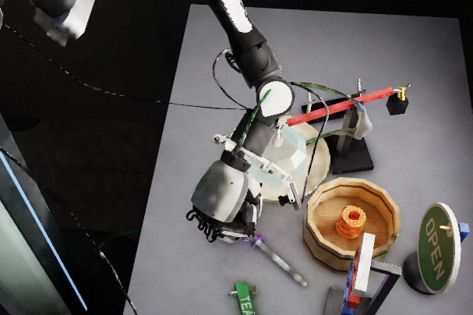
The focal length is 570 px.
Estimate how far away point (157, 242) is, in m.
1.008
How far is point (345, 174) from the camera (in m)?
1.057
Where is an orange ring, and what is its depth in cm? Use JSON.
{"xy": [348, 210], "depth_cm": 93.3}
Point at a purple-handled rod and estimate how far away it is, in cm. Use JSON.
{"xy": [265, 249], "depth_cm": 96.9}
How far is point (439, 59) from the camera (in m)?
1.194
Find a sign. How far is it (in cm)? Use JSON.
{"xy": [435, 249], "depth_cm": 86.0}
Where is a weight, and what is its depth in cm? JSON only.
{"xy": [400, 99], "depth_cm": 94.9}
